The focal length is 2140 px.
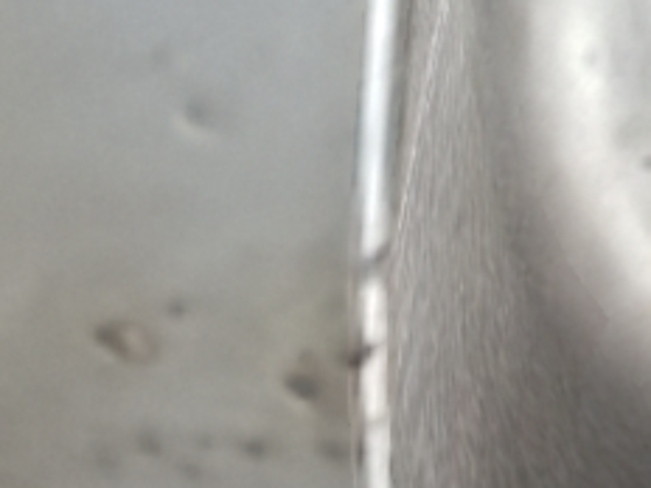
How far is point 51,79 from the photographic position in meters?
0.21

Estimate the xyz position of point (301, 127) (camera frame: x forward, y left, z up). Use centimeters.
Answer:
(21.6, 0.2, 1.2)

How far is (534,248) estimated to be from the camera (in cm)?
33.7

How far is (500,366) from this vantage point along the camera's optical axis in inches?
12.41

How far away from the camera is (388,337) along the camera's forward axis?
23.5cm

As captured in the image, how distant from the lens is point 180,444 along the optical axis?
0.799ft

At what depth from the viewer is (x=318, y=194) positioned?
221 millimetres

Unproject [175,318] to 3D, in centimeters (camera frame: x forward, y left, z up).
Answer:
(23.2, 1.6, -0.8)

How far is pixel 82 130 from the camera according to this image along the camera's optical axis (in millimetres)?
218

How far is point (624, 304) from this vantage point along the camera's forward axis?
35.1 cm

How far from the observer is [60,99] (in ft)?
0.71
